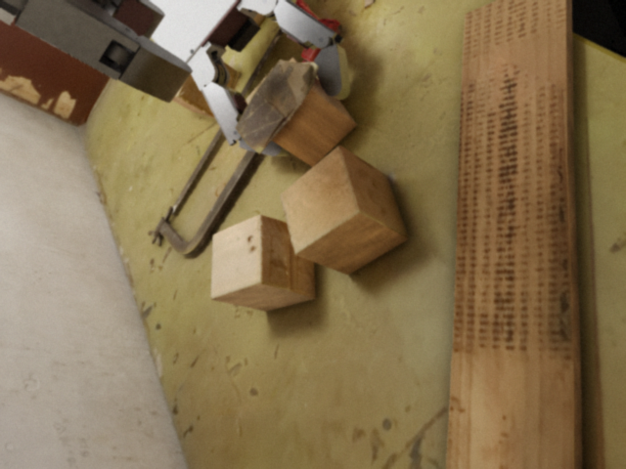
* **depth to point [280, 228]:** 54.2 centimetres
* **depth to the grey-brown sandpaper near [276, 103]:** 56.4 centimetres
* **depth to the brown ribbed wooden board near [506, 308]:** 39.6 centimetres
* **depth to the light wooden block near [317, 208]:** 47.6 centimetres
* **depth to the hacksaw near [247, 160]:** 68.1 centimetres
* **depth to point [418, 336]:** 45.7 centimetres
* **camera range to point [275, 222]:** 54.0 centimetres
